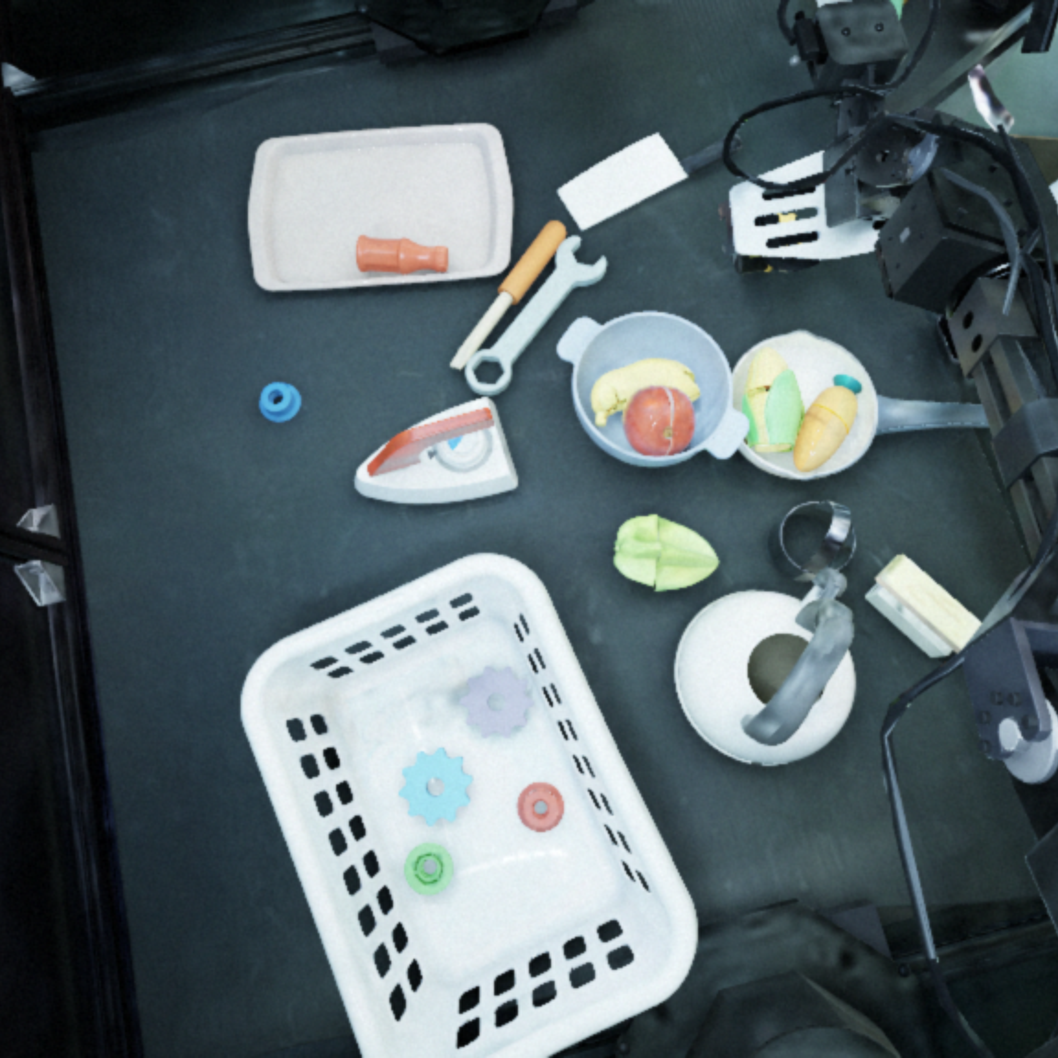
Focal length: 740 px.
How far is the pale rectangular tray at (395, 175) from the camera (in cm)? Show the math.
Actual span: about 22.8 cm
Edge pixels: (248, 216), (512, 197)
Apparent span = sqrt((512 - 248)^2 + (216 - 197)^2) = 265 px
Depth = focal length * actual span / apparent span = 740 * 22.8 / 265 = 63.7 cm
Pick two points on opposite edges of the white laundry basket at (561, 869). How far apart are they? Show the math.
Actual span: about 27.2 cm
Edge pixels: (358, 606), (559, 1050)
Apparent span = sqrt((559 - 358)^2 + (1050 - 606)^2) = 487 px
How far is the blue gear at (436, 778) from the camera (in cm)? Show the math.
Actual span: about 5.4 cm
Edge pixels: (429, 826), (442, 747)
Apparent span = sqrt((442 - 429)^2 + (826 - 747)^2) = 80 px
Depth = focal length * actual span / apparent span = 740 * 5.4 / 80 = 50.0 cm
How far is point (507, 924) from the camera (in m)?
0.522
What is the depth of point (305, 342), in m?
0.630
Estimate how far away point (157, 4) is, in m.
0.713
